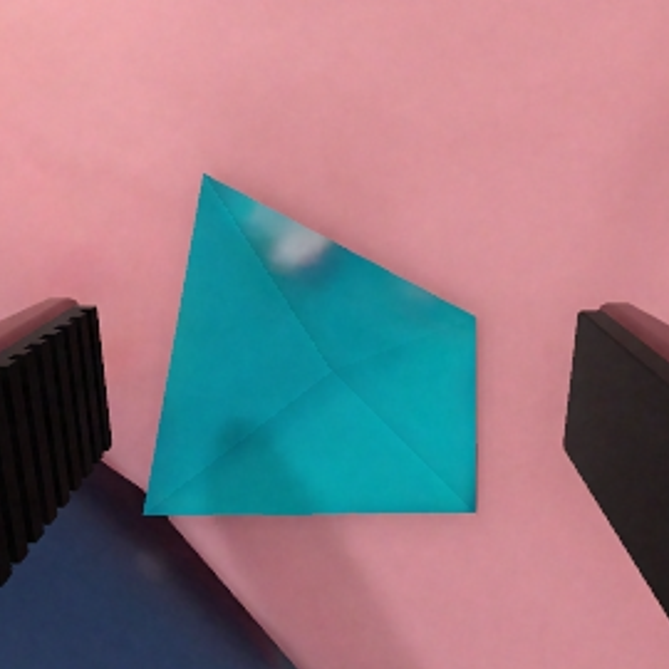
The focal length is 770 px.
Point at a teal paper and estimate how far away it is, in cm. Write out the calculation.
Location: (372, 422)
Endpoints: (173, 344), (475, 344)
Apparent size = 475 - 173 = 302 px
Real size ~ 5.5 cm
Distance from the camera = focal length * real size / apparent size = 770 * 5.5 / 302 = 14.0 cm
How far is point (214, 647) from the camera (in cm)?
14.0
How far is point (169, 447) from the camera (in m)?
0.139
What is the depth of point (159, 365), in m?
0.142
